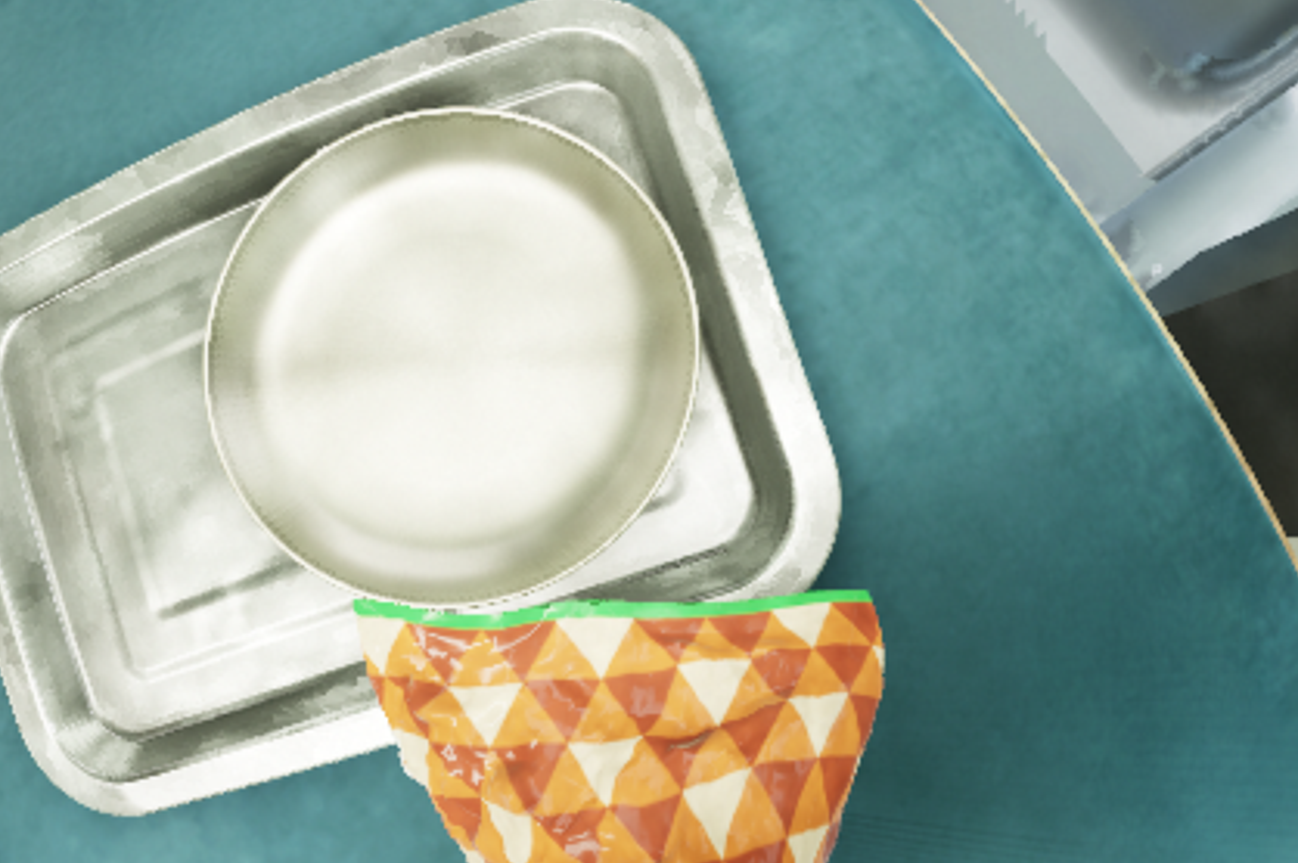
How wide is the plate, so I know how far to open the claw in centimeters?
14 cm
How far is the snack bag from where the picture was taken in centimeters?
16 cm
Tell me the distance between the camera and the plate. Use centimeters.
26 cm
